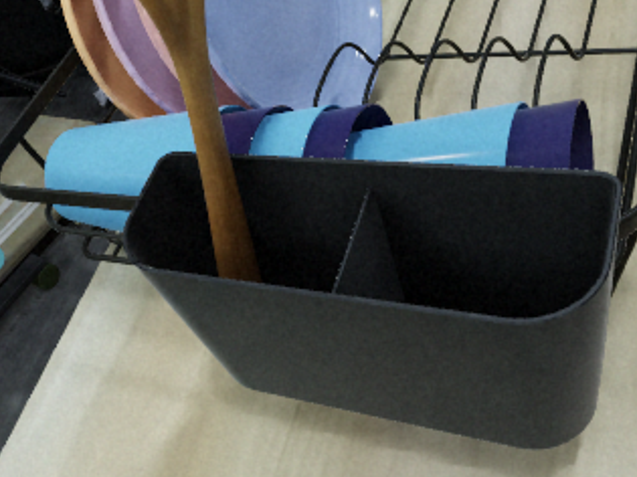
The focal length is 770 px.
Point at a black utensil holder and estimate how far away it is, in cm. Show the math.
Location: (379, 336)
Edge pixels: (156, 289), (608, 312)
Size in pixels = √((608 - 156)² + (312 - 289)²) = 453 px
Actual size ≈ 13.6 cm
Distance = focal length · actual size / size in pixels = 770 · 13.6 / 453 = 23.1 cm
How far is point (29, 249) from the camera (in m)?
1.717
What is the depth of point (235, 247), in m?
0.279
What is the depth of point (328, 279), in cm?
31.3
